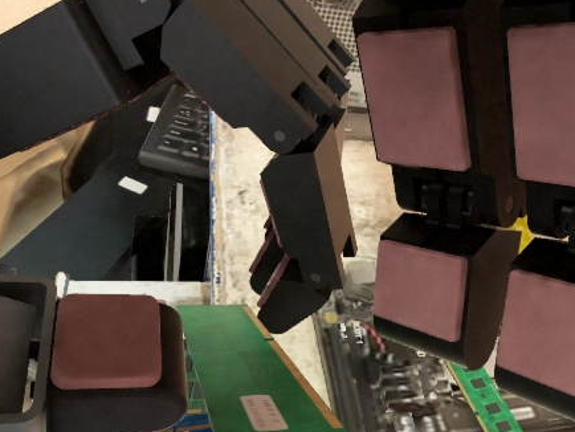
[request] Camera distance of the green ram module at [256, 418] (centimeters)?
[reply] 14.8 centimeters
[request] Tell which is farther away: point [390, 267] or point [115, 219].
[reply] point [115, 219]
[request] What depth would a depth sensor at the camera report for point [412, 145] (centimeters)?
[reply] 13.4 centimeters
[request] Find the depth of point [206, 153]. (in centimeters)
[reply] 74.4 centimeters
